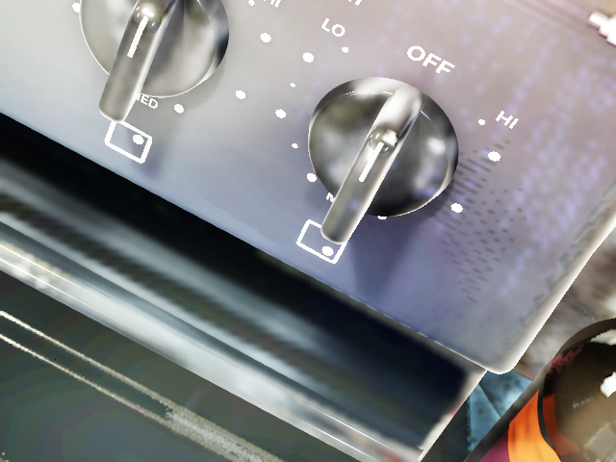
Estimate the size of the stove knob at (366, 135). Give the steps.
Real size ≈ 4.5 cm
Endpoints: (342, 83), (403, 214)
Size in pixels = √((403 - 342)² + (214 - 83)²) = 145 px
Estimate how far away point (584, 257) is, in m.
0.571
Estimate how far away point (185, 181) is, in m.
0.607
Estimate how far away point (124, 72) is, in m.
0.554
